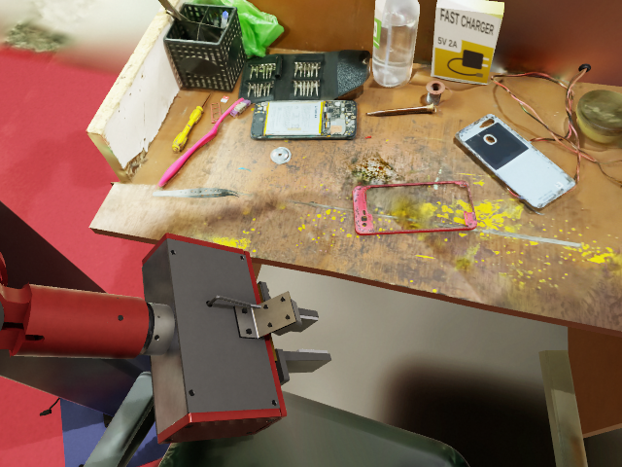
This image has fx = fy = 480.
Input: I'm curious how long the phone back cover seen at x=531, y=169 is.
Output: 15.6 centimeters
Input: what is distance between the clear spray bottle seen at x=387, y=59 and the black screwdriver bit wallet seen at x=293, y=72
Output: 15.8 centimeters
